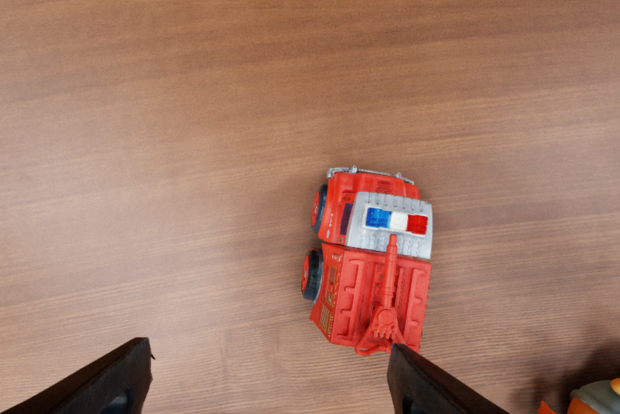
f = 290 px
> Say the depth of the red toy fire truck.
135 mm
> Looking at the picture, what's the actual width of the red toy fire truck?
69 mm
